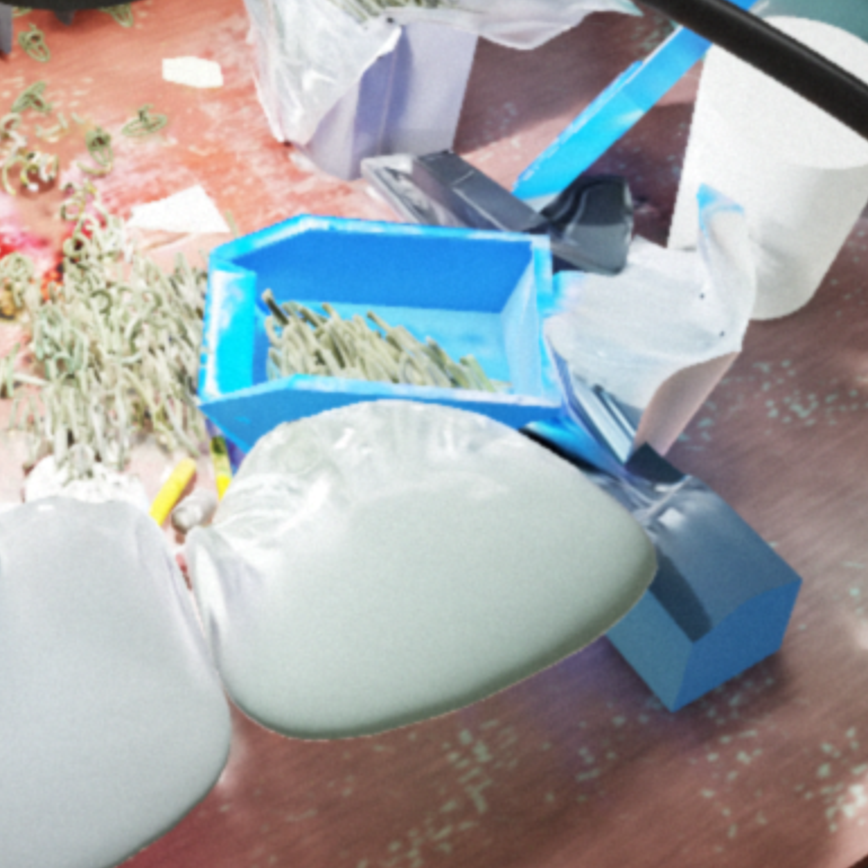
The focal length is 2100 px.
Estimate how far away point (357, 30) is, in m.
1.19
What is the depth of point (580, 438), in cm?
107.6
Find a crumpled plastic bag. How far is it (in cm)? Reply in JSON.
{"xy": [672, 352], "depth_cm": 110.9}
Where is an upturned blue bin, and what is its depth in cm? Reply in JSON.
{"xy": [605, 113], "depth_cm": 115.6}
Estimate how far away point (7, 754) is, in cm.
88.9
